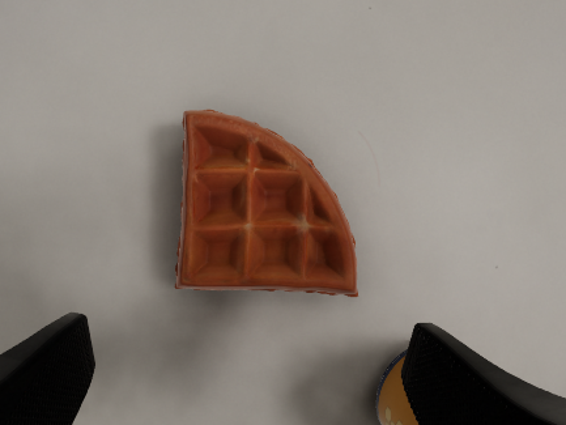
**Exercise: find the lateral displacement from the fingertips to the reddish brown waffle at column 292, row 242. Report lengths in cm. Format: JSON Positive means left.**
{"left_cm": -1.9}

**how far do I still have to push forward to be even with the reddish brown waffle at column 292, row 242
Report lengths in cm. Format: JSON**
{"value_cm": 6.7}

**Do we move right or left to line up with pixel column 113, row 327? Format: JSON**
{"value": "left"}

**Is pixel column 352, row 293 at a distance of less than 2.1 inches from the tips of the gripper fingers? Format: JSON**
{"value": false}

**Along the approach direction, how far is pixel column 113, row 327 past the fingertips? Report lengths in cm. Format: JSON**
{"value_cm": 7.9}

